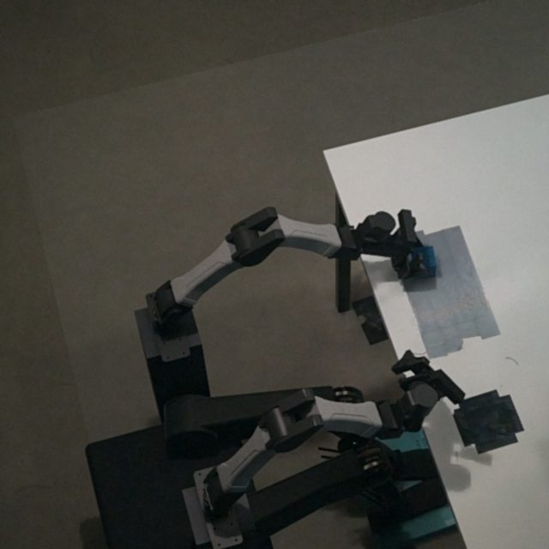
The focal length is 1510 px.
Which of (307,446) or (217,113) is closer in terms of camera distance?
(307,446)

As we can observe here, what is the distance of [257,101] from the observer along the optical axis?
16.470 ft

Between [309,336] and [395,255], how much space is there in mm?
947

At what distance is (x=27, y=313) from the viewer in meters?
4.638

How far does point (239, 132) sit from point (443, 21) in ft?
2.706

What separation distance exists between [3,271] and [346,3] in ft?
5.004

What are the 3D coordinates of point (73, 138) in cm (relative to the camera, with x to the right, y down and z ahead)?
(-66.3, -44.8, 497.1)

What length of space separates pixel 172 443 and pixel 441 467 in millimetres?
719

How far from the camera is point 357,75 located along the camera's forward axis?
5061 mm

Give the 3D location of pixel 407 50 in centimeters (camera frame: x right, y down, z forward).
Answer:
(45.2, -76.0, 510.8)

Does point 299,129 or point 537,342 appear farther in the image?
point 299,129

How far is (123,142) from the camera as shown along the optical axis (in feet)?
16.254

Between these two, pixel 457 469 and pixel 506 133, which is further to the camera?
pixel 506 133

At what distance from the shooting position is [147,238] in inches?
187.48

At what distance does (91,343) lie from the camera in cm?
457.6

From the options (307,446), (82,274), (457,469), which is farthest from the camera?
(82,274)

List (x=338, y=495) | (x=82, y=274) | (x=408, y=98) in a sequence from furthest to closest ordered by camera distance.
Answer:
1. (x=408, y=98)
2. (x=82, y=274)
3. (x=338, y=495)

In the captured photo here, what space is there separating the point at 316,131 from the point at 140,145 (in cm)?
58.2

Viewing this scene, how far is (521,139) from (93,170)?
1.549 meters

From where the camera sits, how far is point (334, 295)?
4630mm

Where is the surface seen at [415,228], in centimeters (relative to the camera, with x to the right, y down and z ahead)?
(36.0, -11.7, 385.0)

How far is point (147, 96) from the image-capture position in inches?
198.74

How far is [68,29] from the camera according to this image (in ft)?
17.088
